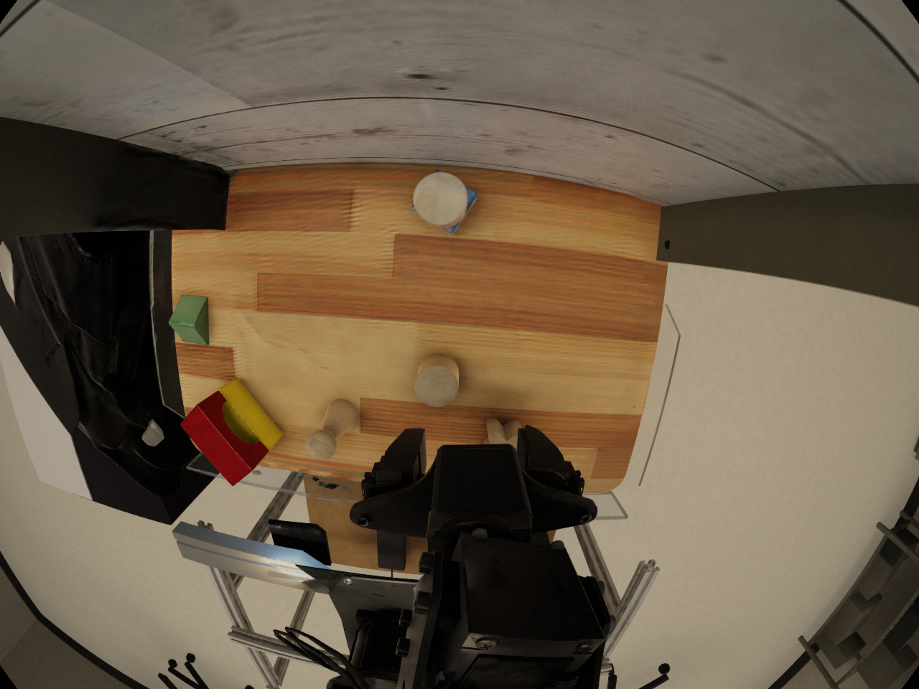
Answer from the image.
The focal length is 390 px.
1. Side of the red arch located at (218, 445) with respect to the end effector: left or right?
Left, judging by the image.
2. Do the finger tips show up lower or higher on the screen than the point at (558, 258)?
The finger tips are lower in the picture.
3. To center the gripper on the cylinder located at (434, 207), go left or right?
For the cylinder located at (434, 207), it's left.
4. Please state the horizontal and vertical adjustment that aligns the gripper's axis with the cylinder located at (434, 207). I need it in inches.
Move the gripper 0.8 in left and 4.9 in up.
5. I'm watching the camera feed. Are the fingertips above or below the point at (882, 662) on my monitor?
In the photo, the fingertips are above the point at (882, 662).
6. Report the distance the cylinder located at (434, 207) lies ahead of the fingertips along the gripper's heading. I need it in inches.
Roughly 0.7 in.
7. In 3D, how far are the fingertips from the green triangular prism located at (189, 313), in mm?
Looks like 237 mm.
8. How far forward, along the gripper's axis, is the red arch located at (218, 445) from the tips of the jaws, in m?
About 0.015 m, forward only.
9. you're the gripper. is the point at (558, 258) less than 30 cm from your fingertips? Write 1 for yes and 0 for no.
1
